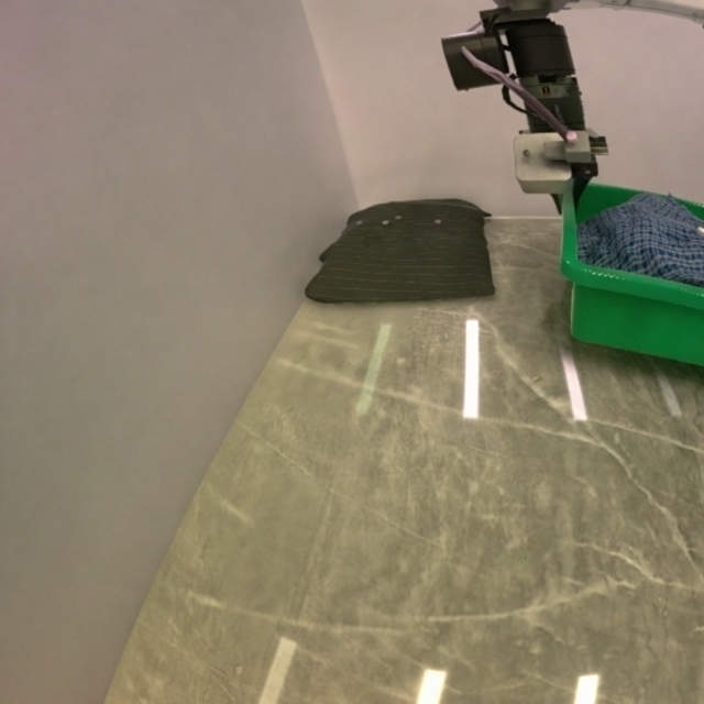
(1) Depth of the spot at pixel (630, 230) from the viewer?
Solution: 0.186 m
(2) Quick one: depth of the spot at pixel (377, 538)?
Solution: 0.198 m
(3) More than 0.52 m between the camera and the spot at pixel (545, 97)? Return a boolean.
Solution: False
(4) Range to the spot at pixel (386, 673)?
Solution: 0.132 m
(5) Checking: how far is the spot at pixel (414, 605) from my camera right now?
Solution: 0.160 m
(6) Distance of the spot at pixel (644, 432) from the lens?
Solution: 0.190 m
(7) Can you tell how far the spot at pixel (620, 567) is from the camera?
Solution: 0.135 m
